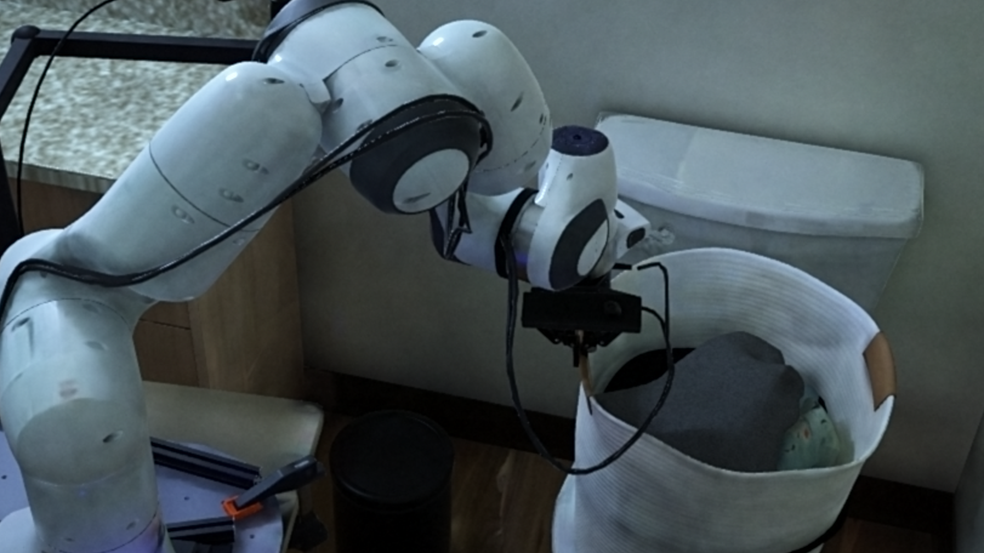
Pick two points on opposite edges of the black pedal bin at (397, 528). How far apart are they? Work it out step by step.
Physical size: about 19.3 cm
Opposite edges: (333, 517), (451, 517)
Apparent size = 451 - 333 = 118 px
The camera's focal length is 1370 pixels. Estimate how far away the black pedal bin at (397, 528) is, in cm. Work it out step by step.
Depth = focal length * physical size / apparent size = 1370 * 19.3 / 118 = 224.1 cm
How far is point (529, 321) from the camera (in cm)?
152.1
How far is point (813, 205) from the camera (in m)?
1.957
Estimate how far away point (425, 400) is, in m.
2.619
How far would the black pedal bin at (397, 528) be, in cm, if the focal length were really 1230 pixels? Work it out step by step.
Depth = focal length * physical size / apparent size = 1230 * 19.3 / 118 = 201.2 cm
